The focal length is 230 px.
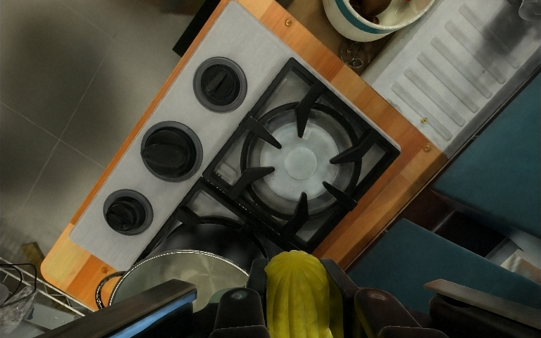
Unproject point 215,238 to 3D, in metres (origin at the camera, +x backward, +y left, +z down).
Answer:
(-0.179, 0.043, 0.055)

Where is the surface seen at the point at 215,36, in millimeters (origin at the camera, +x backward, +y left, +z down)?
(-203, 49, -119)

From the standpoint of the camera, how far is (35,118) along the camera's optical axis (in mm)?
781

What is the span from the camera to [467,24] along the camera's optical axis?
0.714 feet

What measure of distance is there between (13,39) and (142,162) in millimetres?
969

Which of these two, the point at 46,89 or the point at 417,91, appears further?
the point at 46,89

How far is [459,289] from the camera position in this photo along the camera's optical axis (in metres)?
0.060

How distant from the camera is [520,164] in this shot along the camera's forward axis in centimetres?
14.1

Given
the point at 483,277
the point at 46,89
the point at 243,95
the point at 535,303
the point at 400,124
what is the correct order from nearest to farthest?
the point at 535,303
the point at 483,277
the point at 243,95
the point at 400,124
the point at 46,89

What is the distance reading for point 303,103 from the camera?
195 mm

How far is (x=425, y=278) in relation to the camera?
0.461ft

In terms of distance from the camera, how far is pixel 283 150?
0.216 m

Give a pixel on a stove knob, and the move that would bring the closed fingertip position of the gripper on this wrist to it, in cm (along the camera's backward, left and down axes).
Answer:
(127,212), offset (-10.8, 14.9, -1.0)

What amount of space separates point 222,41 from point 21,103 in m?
0.995

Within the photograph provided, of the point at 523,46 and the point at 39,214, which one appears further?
the point at 39,214

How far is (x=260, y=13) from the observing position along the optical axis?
214 millimetres

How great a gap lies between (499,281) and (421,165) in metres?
0.157

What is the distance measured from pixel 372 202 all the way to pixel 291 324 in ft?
0.657
